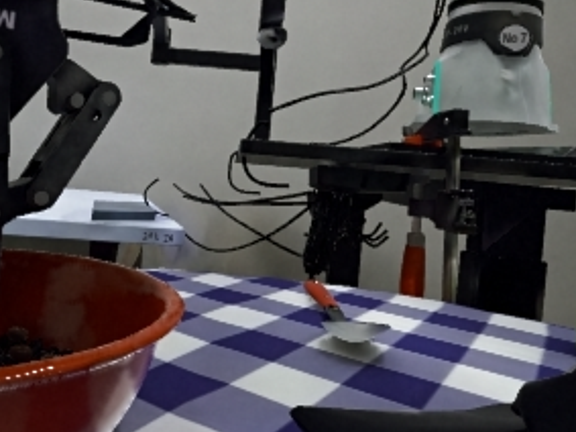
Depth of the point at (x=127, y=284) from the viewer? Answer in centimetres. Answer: About 22.9 centimetres.
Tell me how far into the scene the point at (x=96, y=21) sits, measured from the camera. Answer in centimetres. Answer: 143.9 centimetres or so.
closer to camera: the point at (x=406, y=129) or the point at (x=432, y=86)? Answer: the point at (x=406, y=129)
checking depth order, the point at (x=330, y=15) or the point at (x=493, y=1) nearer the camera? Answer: Going with the point at (x=493, y=1).
